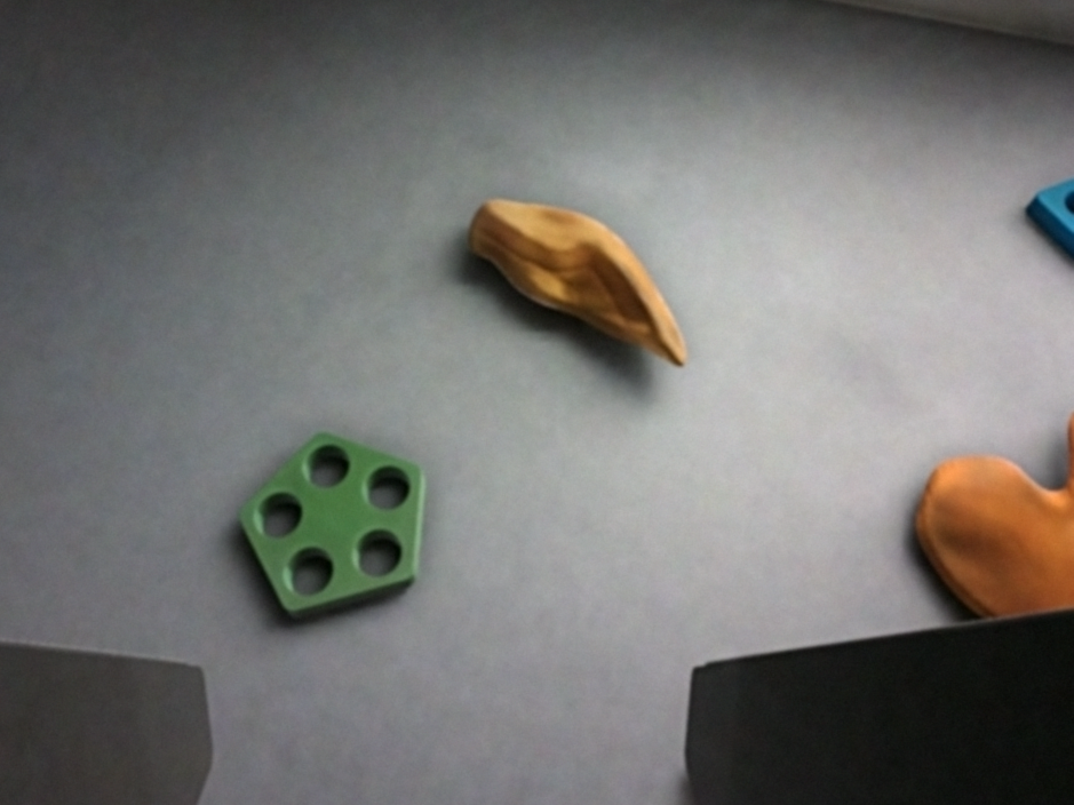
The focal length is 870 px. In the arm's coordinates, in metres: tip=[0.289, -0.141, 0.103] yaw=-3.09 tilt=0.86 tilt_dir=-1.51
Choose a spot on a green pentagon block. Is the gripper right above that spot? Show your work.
Green pentagon block: at (325, 512)
Spot straight below the gripper: (482, 784)
Error right in the picture ≈ -0.043 m
Error up in the picture ≈ 0.065 m
Picture right, in the arm's axes = (cos(yaw), sin(yaw)) = (cos(-3.09), sin(-3.09)) = (-0.999, -0.052)
Picture up, in the arm's axes = (-sin(yaw), cos(yaw)) = (0.052, -0.999)
Move = error right · picture right + error up · picture up = -0.043 · (-0.999, -0.052) + 0.065 · (0.052, -0.999) = (0.046, -0.063) m
Target = tip + move = (0.289, -0.141) + (0.046, -0.063) = (0.335, -0.204) m
Distance to move = √(0.046² + (-0.063)²) = 0.078 m
Lined up (within 0.02 m)? 0.078 ≥ 0.02, so no
